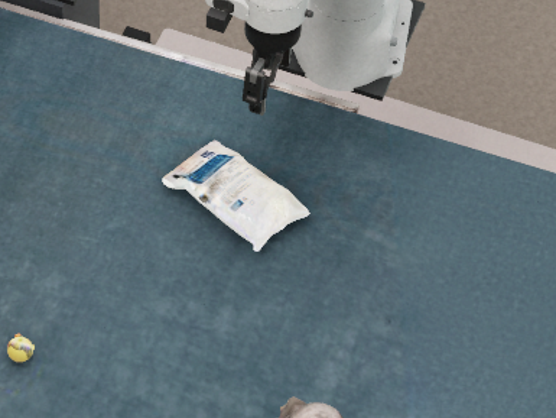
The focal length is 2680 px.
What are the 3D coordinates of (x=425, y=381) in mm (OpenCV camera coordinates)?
(204, 238, 3704)

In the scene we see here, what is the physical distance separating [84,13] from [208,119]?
14.44 inches

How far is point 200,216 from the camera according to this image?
3.86m

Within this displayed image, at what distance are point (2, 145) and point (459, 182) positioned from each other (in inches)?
26.50

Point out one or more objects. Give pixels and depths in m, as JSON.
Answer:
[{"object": "white pouch", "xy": [259, 197], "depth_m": 3.823}]

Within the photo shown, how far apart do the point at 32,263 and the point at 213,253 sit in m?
0.26

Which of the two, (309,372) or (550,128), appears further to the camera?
(550,128)

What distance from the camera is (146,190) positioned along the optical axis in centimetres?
388.6

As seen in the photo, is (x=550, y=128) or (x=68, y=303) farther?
(x=550, y=128)

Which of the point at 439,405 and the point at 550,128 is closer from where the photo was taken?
the point at 439,405

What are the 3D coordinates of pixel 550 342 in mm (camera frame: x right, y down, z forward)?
(383, 186, 3751)

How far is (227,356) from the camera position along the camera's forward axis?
3.72m

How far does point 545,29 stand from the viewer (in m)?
5.09

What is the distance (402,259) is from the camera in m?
3.83

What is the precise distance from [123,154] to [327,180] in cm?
30.1

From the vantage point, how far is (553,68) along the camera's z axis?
5.03 metres

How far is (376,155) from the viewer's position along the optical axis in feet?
12.93

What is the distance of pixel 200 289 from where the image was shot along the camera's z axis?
3.78 m
